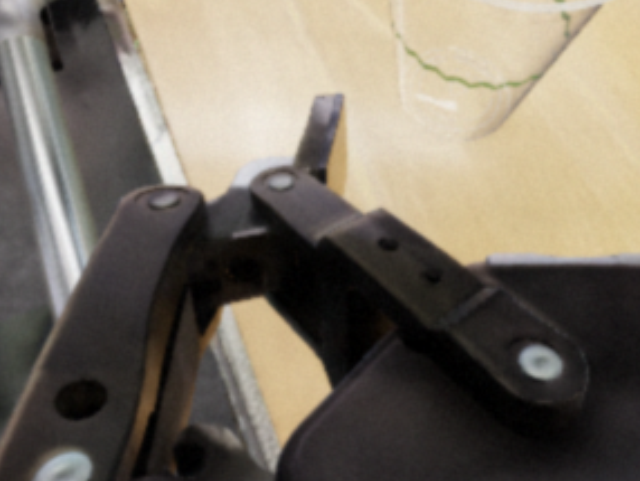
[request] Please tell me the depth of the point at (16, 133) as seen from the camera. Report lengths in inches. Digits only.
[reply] 11.6
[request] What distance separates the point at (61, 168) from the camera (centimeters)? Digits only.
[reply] 28.6
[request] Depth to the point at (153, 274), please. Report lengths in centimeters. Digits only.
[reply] 8.8
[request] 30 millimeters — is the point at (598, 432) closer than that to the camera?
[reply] No.
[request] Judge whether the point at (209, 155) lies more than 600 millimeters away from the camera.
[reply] No.
